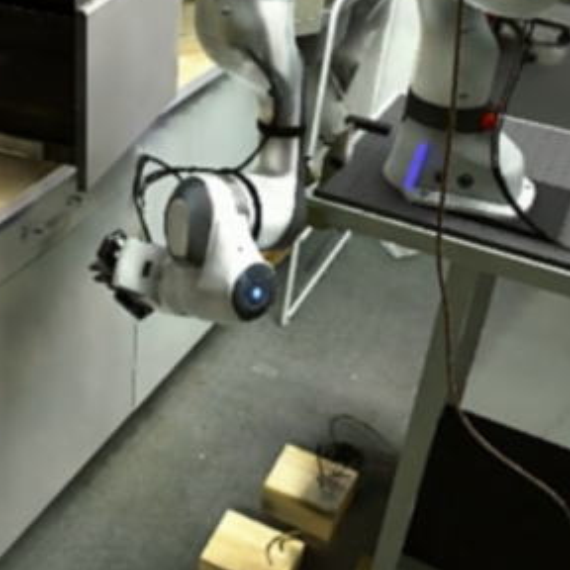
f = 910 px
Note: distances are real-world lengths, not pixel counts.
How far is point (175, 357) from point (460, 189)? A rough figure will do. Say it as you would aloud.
One hundred four centimetres
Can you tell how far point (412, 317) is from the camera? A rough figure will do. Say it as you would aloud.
Two hundred seventy-two centimetres
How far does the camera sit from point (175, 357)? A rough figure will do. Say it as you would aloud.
Two hundred twenty-two centimetres
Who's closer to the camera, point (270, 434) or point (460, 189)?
Point (460, 189)
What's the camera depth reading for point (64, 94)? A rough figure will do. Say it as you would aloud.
One hundred twenty-two centimetres
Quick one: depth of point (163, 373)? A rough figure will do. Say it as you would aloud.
Two hundred eighteen centimetres
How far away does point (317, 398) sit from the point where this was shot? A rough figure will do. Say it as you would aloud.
Two hundred thirty-eight centimetres
